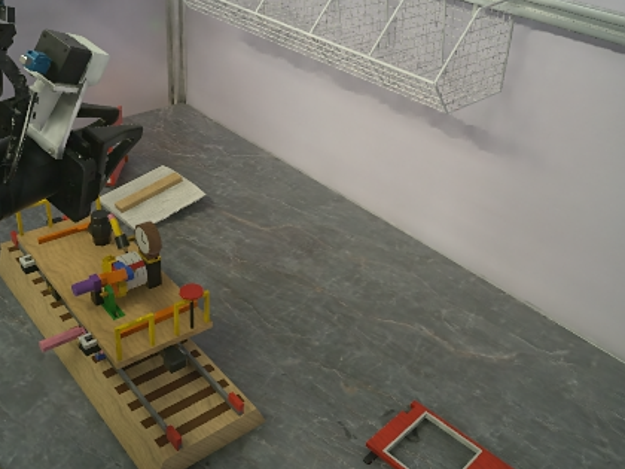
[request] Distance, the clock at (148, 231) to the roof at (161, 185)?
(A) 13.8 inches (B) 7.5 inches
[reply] (A) 13.8 inches
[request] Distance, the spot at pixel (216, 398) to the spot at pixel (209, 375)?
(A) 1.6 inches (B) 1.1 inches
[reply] (B) 1.1 inches
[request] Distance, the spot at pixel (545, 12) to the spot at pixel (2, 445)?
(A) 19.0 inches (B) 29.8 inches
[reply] (B) 29.8 inches
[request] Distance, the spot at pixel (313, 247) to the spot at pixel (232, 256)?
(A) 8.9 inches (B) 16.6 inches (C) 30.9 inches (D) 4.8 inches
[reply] (D) 4.8 inches
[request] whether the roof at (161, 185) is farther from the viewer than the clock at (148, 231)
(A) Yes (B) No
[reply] (A) Yes
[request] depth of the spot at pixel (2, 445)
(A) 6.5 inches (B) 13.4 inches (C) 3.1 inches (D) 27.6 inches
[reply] (D) 27.6 inches
